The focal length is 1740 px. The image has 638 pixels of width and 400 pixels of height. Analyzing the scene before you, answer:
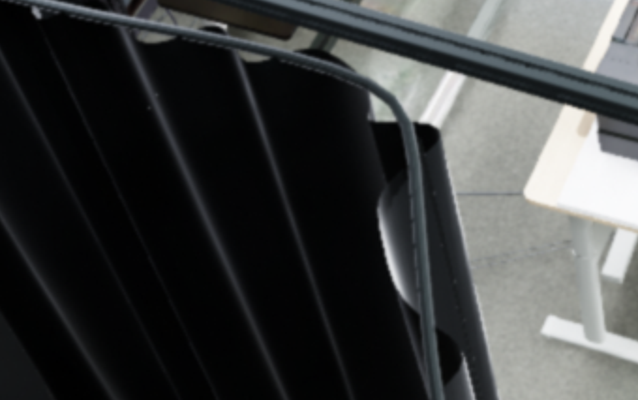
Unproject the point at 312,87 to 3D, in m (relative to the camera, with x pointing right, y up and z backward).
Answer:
(-0.010, 0.167, -2.573)

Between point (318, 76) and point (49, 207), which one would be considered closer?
point (318, 76)

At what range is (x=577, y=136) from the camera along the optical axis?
14.414 ft

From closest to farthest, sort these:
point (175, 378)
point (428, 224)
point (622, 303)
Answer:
point (428, 224) → point (175, 378) → point (622, 303)

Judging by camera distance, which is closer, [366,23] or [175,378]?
[366,23]

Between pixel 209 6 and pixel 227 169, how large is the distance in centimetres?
211.1

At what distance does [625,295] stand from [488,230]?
470 millimetres

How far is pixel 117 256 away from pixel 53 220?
14.4cm

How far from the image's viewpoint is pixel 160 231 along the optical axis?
3106 millimetres

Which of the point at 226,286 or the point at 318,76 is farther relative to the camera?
the point at 226,286

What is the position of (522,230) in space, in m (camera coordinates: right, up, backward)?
(0.605, -0.090, -5.148)

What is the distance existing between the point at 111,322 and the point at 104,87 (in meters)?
0.903

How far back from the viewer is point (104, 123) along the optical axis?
2.848 m

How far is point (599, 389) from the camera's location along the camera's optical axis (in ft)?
15.727

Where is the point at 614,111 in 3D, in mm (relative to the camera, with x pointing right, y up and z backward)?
(498, 148, -2909)

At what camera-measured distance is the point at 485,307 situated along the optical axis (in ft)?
16.468

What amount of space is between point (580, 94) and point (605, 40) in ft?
5.553

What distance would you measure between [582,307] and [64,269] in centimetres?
176.3

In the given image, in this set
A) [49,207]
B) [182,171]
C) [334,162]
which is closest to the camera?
[334,162]

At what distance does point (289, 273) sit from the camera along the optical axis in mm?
3104

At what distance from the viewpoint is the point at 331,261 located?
2.937 meters

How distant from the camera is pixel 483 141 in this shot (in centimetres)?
536.6

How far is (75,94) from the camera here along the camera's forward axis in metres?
2.785
